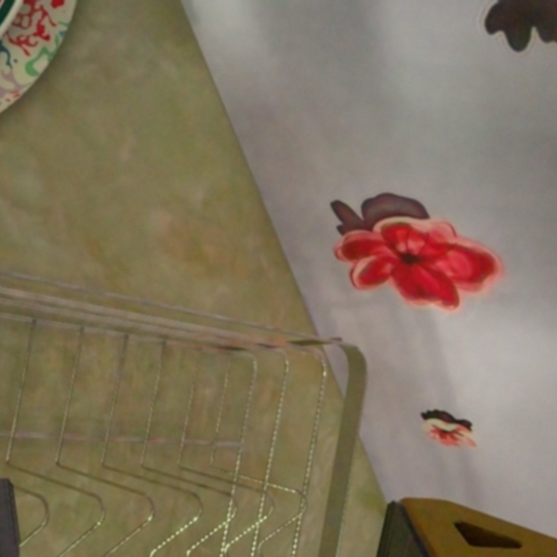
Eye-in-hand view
Question: How far past the fingertips, in the pointing direction, is the spot at pixel 64,423? Measure in cm. Leave out the unit.
Answer: 26.6

Question: How far past the fingertips, in the pointing direction, is the spot at pixel 467,338? Measure in cm. Leave out the unit.
Answer: 36.6

Question: How far past the fingertips, in the pointing direction, is the spot at pixel 57,159? Measure in cm. Leave out the unit.
Answer: 35.7

Question: need to line the fingers up with the spot at pixel 64,423, which way, left or right?
Answer: left

Question: How far should the hand move laterally to line up with the spot at pixel 467,338? Measure in cm.
Answer: right by 15.7

Question: Which side of the fingers is the spot at pixel 57,159 on, and how far over? Measure in cm.
Answer: left by 9.8

